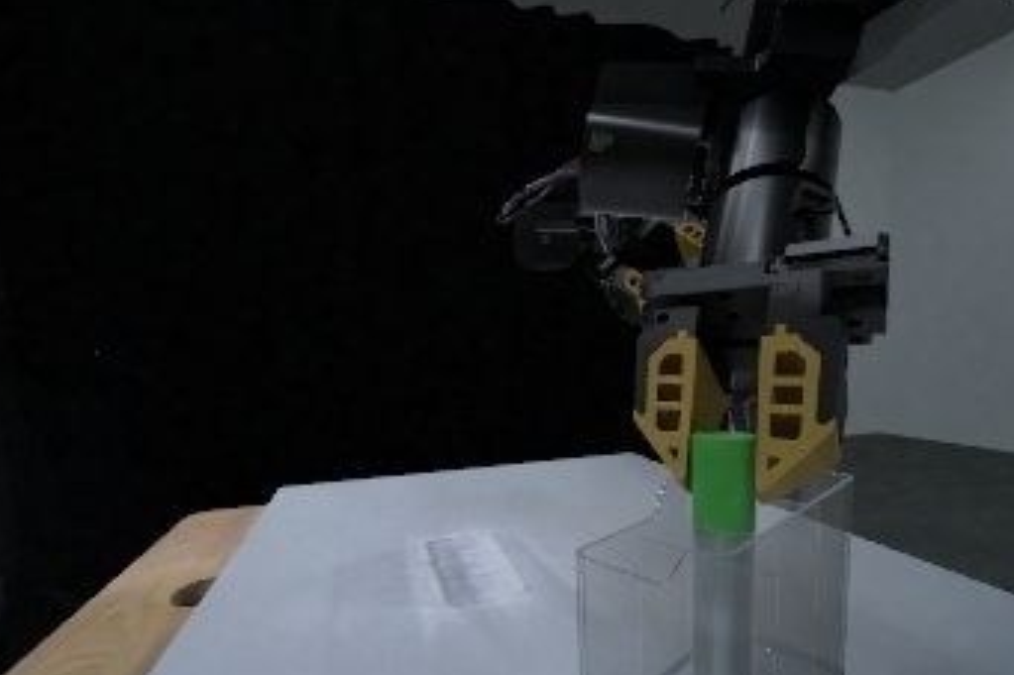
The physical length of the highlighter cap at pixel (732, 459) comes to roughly 40 mm.
